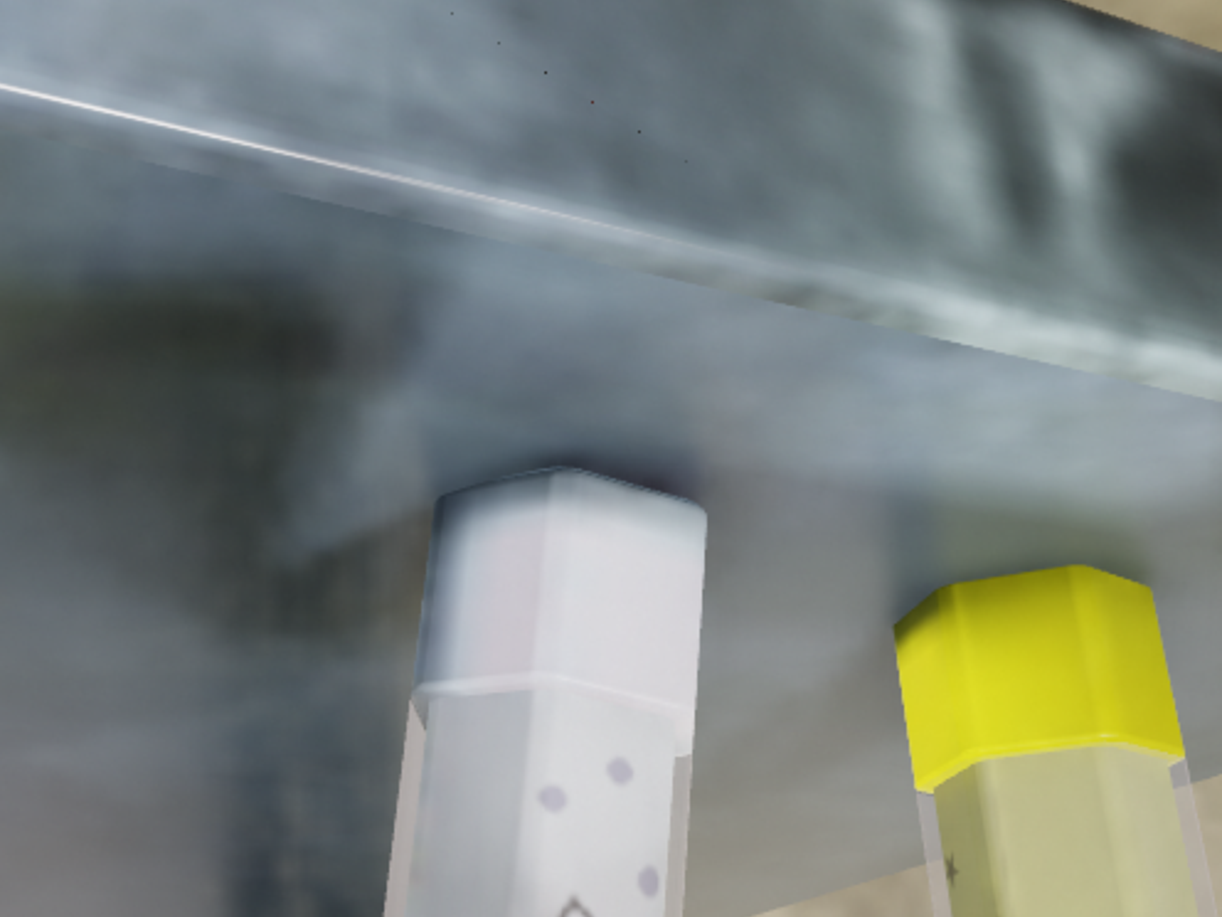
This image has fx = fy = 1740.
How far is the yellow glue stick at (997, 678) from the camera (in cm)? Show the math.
True span ≈ 2.3 cm
Opposite edges: (902, 692), (1164, 655)
Span in pixels = √((1164 − 902)² + (692 − 655)²) = 265 px
Depth = focal length × true span / span in pixels = 1740 × 2.3 / 265 = 15.1 cm
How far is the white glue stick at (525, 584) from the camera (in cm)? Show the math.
True span ≈ 2.0 cm
Opposite edges: (426, 577), (701, 598)
Span in pixels = √((701 − 426)² + (598 − 577)²) = 276 px
Depth = focal length × true span / span in pixels = 1740 × 2.0 / 276 = 12.6 cm
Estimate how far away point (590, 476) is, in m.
0.127
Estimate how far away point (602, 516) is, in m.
0.126
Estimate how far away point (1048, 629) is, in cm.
15.1
